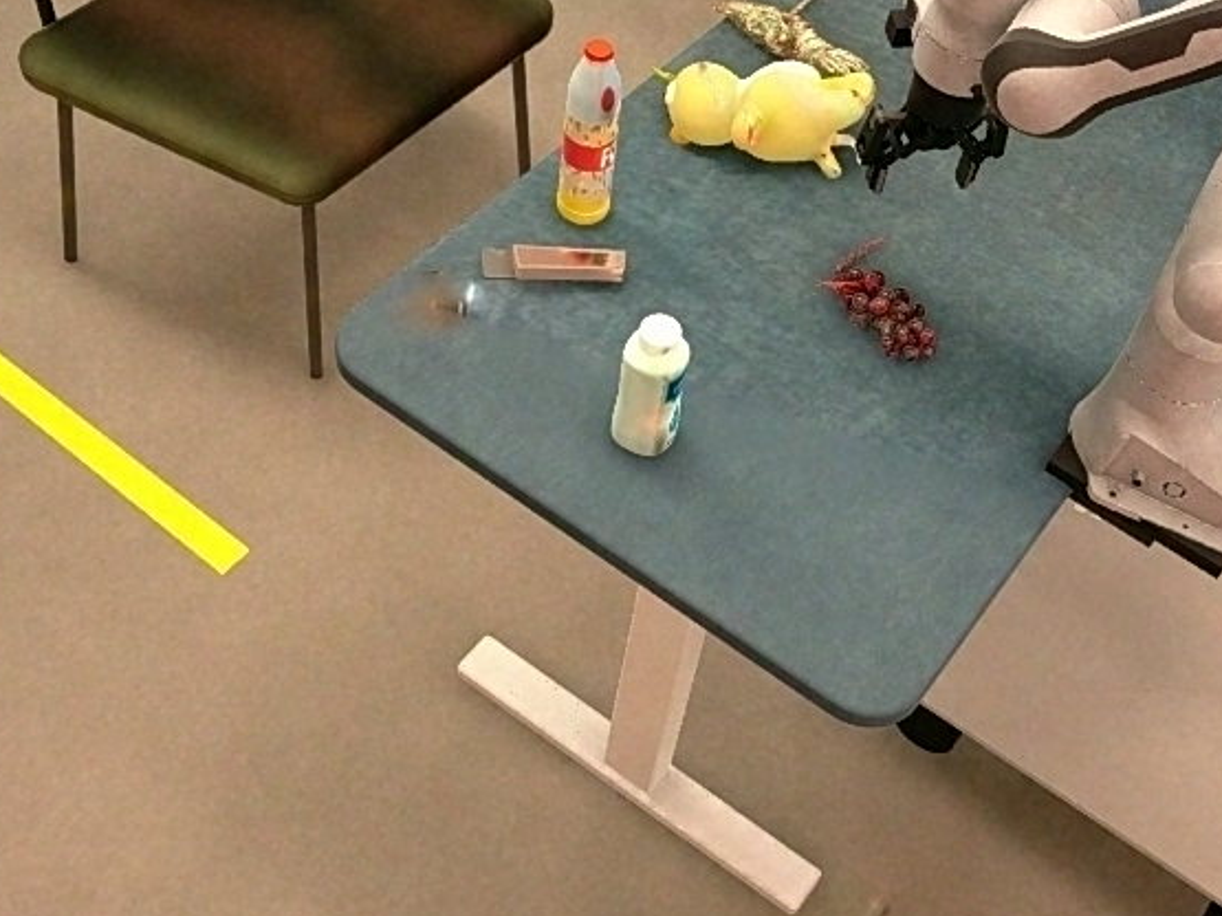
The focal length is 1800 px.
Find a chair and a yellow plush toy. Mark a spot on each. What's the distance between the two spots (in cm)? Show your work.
Chair: pixel (351, 56), depth ≈ 262.3 cm
Yellow plush toy: pixel (789, 100), depth ≈ 198.5 cm
Offset in the image plane ≈ 64.3 cm
Depth offset = 262.3 - 198.5 = 63.8 cm
Distance = sqrt(offset in the image plane^2 + depth offset^2) = sqrt(64.3^2 + 63.8^2) = 90.6 cm
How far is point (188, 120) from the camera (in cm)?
250.0
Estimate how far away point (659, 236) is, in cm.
196.5
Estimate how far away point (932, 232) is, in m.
2.032
